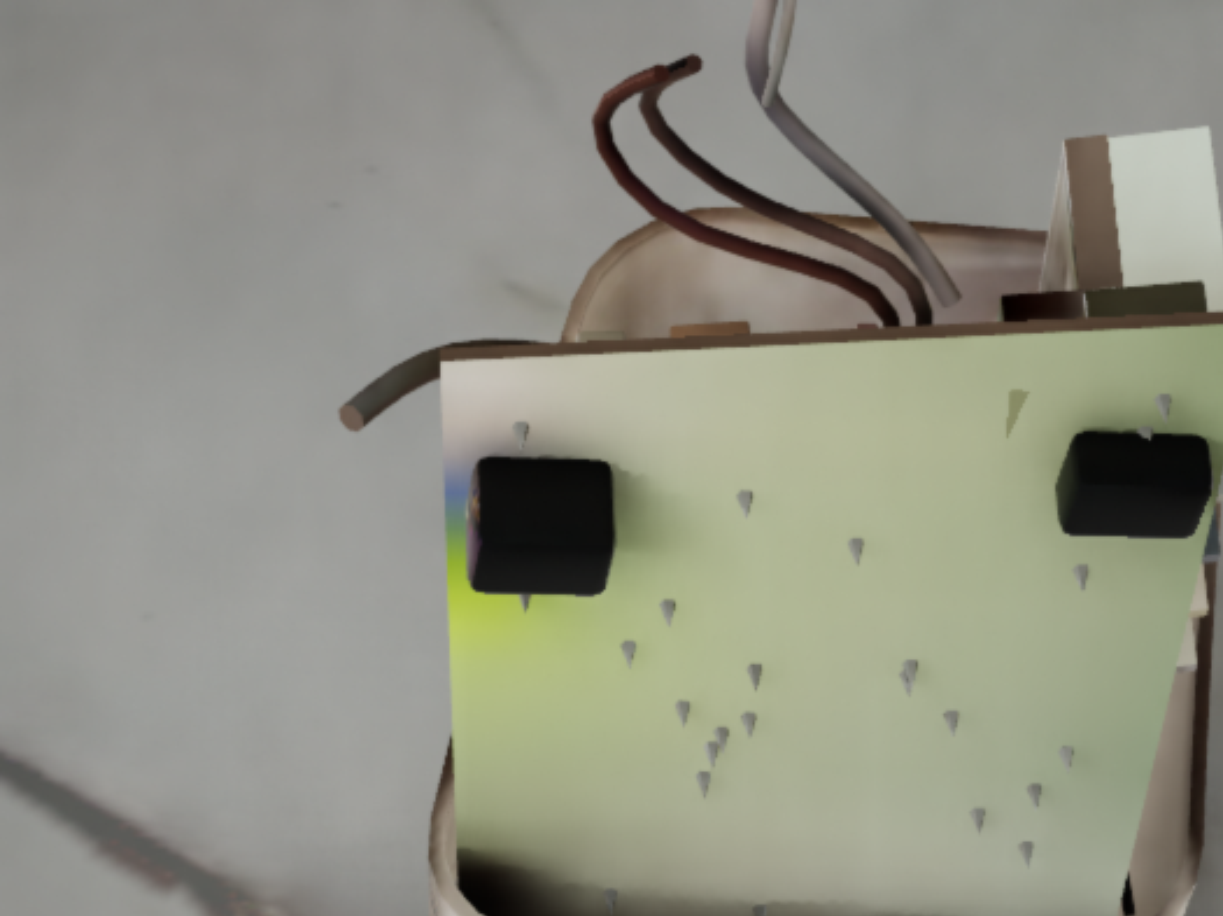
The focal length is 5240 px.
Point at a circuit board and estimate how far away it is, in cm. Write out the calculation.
Pixel: (960, 623)
Opposite edges: (442, 470), (1204, 577)
Size in the image = √((1204 - 442)² + (577 - 470)²) = 769 px
Actual size ≈ 7.7 cm
Distance from the camera = focal length × actual size / size in the image = 5240 × 7.7 / 769 = 52.5 cm
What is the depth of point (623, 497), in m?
0.514
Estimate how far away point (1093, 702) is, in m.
0.546
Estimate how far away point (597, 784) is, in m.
0.562
